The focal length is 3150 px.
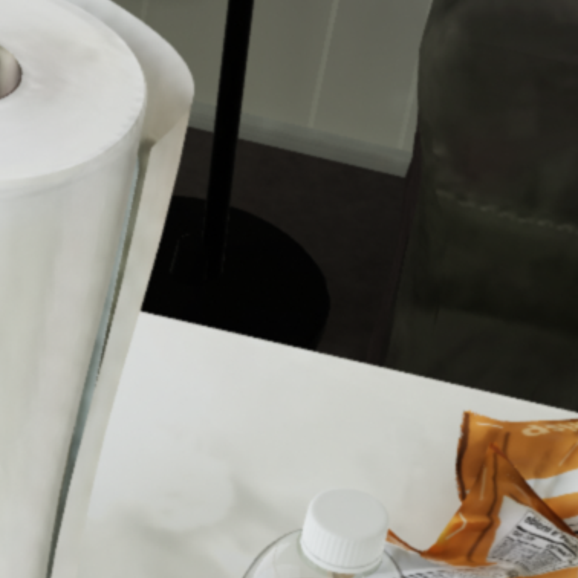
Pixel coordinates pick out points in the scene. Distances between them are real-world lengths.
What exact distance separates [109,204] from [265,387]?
36.7cm

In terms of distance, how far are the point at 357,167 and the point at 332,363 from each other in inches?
58.77

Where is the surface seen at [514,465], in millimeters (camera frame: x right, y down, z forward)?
(97, 76, 1353)

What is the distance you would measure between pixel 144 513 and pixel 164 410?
7.1 centimetres

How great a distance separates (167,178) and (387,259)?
5.709ft

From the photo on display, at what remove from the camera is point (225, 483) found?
1367mm

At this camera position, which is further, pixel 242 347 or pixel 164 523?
pixel 242 347

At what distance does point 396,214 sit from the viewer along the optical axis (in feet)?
9.455

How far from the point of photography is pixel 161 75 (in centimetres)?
111.8

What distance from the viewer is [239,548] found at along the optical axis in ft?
4.378

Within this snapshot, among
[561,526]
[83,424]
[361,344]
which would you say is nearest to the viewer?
[83,424]

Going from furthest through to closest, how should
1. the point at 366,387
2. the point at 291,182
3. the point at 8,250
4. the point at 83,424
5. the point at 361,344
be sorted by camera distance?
the point at 291,182 → the point at 361,344 → the point at 366,387 → the point at 83,424 → the point at 8,250

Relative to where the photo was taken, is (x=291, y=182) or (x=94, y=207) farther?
(x=291, y=182)

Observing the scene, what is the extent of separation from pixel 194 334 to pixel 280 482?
10.6 cm

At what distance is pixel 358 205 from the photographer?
2883mm

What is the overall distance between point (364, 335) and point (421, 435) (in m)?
1.309

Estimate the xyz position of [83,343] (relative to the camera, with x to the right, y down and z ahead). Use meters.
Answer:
(-0.072, 0.019, 1.109)

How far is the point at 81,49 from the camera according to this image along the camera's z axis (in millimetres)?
1091

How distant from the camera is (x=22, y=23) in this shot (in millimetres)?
1096

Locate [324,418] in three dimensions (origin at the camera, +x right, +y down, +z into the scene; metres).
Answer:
(0.016, 0.058, 1.415)

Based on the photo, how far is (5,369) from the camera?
1.080m

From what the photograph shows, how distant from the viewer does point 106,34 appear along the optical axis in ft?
3.619

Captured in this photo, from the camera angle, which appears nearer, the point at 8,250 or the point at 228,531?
the point at 8,250
